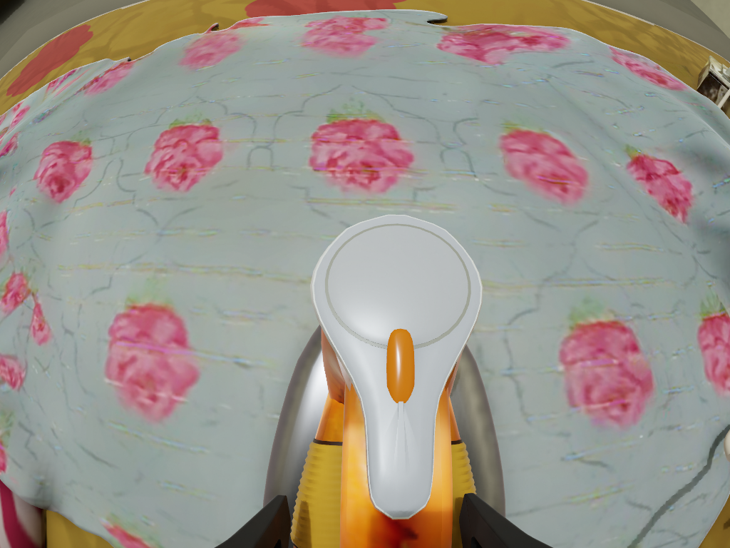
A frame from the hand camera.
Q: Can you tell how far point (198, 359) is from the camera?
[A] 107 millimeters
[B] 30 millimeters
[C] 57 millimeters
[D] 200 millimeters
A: [D] 200 millimeters
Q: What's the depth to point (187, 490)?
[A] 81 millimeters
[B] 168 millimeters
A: [B] 168 millimeters
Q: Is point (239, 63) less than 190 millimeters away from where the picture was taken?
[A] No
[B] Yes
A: [A] No
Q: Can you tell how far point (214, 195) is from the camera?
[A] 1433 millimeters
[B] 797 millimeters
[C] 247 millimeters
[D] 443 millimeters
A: [C] 247 millimeters
